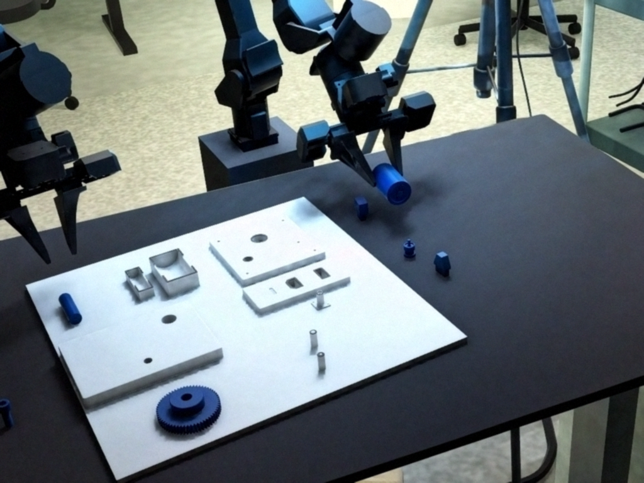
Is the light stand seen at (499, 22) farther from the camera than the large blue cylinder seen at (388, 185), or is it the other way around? the light stand
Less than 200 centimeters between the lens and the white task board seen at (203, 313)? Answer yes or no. yes
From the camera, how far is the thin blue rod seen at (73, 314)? 103.9 centimeters
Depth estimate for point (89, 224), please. 126.3 centimeters
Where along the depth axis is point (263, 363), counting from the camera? 95.8 centimeters
